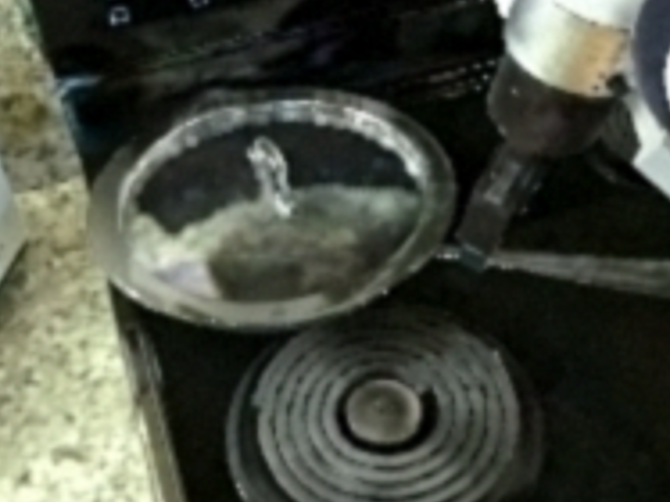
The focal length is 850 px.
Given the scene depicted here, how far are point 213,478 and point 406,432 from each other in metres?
0.14

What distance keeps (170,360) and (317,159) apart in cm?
21.5

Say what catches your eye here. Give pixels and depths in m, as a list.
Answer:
- burner (381, 349): 0.659 m
- glass pan lid (231, 191): 0.721 m

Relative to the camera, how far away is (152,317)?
2.358 feet

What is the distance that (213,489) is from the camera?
0.60 meters

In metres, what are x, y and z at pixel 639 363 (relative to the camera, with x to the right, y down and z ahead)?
(0.235, 0.087, 0.651)

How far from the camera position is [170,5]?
2.510ft

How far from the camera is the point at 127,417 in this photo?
71.5cm

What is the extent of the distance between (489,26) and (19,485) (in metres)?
0.65

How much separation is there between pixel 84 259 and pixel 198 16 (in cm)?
27.2

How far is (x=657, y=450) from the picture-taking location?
0.60m

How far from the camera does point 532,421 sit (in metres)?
0.62

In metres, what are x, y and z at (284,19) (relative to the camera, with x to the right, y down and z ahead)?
(-0.048, -0.225, 0.819)

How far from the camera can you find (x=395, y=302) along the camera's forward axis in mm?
708

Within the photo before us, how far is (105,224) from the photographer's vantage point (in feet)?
2.32
